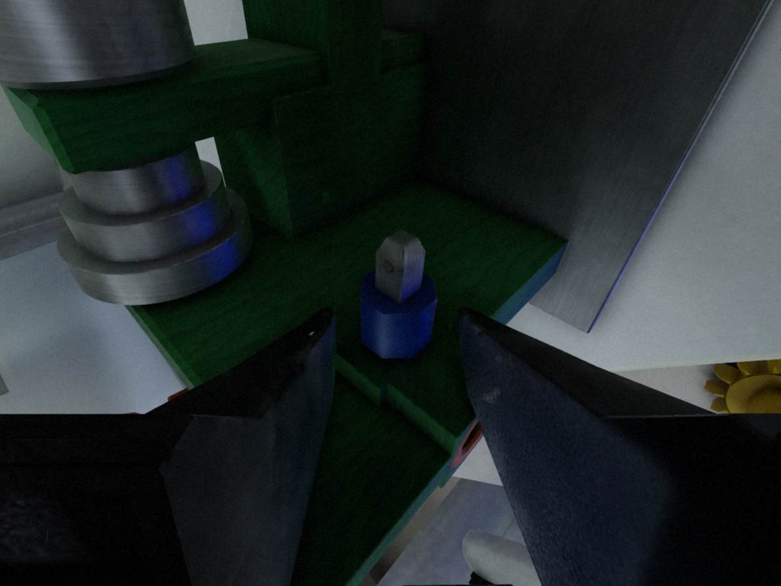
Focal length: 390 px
**Question:** How far forward must the end effector still travel before its fingertips come level with the point at <192, 6>?
**Answer:** 25.4 cm.

**Question:** How far forward must the end effector still travel before its fingertips come level with the point at <589, 185>?
**Answer:** 4.9 cm.

**Question:** How far forward must the end effector still travel before its fingertips come level with the point at <750, 234>?
**Answer:** 2.5 cm.

**Question:** How far apart sideways are the gripper tips and the point at <750, 234>, and in what direction?
**Answer:** Right: 11.6 cm.

**Question:** For the next grasp on the point at <192, 6>, shift left or shift right?
**Answer:** Left.

**Question:** In the tool frame, what's the up-or-down component of the offset to the point at <192, 6> from the tool axis?
**Answer:** Up: 13.5 cm.

**Question:** To center the point at <589, 185> on the gripper's axis, what sideways and vertical motion is required?
**Answer:** Right: 7.4 cm; up: 3.1 cm.

